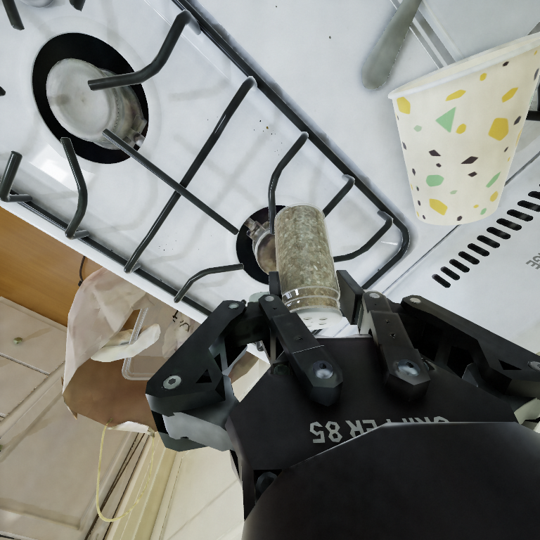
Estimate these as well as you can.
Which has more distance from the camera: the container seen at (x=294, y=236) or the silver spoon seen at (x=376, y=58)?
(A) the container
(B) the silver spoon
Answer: (B) the silver spoon
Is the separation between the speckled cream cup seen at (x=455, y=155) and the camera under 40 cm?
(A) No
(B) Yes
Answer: (B) Yes
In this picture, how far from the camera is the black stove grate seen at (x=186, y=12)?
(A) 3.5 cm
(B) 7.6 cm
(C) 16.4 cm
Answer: (C) 16.4 cm
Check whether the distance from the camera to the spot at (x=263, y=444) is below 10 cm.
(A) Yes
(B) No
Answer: (A) Yes
